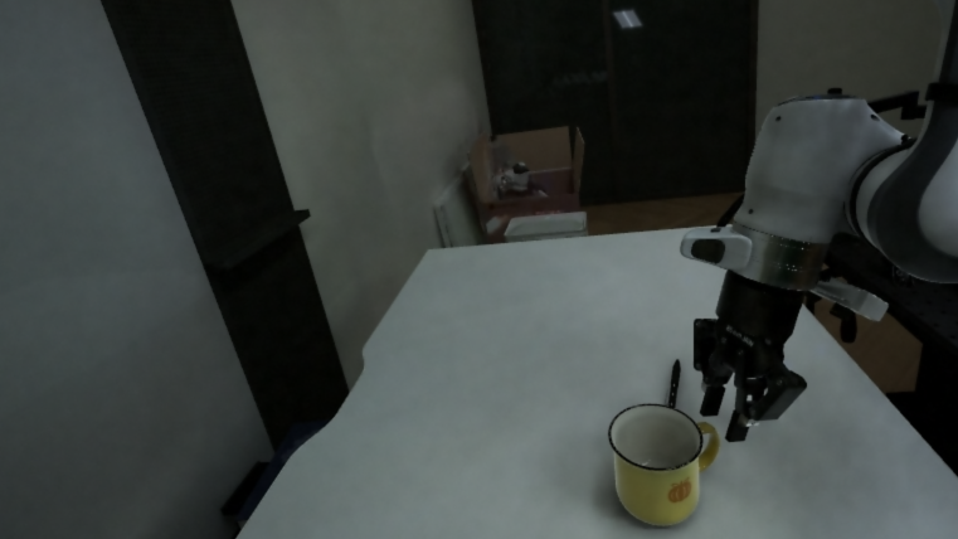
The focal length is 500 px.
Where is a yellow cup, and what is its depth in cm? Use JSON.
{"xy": [643, 462], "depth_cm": 59.3}
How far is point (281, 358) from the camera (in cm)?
114.0
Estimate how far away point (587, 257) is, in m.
1.193
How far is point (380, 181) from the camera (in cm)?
175.9
